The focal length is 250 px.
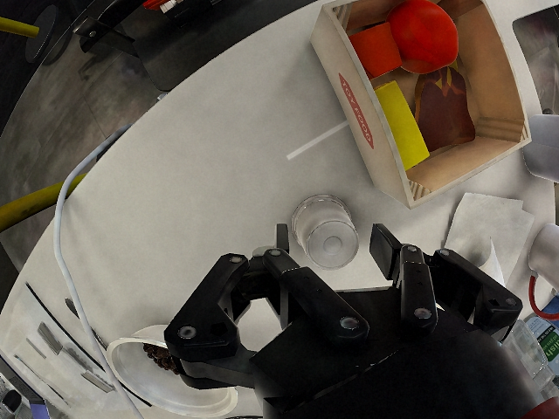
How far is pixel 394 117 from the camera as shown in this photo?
0.15 metres

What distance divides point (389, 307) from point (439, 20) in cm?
16.6

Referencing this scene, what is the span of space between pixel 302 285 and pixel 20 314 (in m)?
0.55

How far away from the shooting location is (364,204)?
0.670ft

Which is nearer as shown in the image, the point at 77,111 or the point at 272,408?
the point at 272,408

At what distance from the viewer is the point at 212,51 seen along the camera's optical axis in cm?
20.0

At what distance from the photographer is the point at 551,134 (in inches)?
5.35

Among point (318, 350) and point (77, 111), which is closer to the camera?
point (318, 350)

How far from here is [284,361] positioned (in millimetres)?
63

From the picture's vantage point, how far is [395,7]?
0.12 m

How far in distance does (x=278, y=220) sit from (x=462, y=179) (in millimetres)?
144

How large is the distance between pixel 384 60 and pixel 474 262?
0.780ft

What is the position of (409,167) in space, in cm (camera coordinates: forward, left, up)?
(16.1, -9.2, 3.0)

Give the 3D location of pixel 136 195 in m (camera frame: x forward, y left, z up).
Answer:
(0.202, 0.128, 0.012)

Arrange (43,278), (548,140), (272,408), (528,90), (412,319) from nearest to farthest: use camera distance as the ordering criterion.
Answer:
(272,408)
(412,319)
(548,140)
(528,90)
(43,278)

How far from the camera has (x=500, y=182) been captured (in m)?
0.20

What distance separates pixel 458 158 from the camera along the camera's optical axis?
0.518 ft
